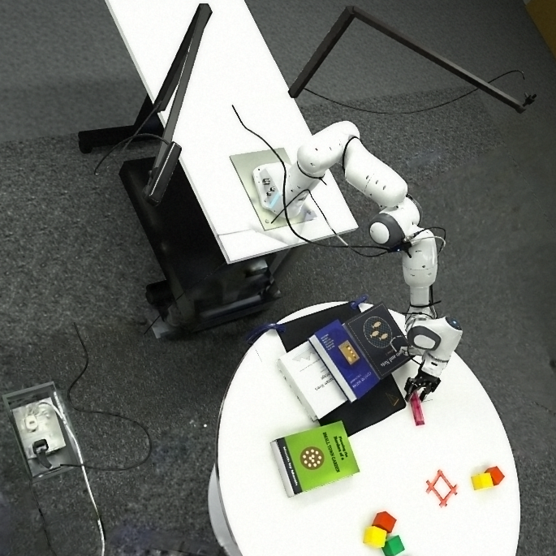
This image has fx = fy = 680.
Estimate the camera's range to the green book at <295, 457>. Tell me briefly.
About 2.06 metres.
Now find how far the spot at <291, 336> is from the blue book at <352, 364>. Tell me briefly.
Close to 0.23 metres.
ok so the spot at <248, 554> and the spot at <447, 518>, which one is further away from the camera in this shot
Tell me briefly.
The more distant is the spot at <447, 518>.
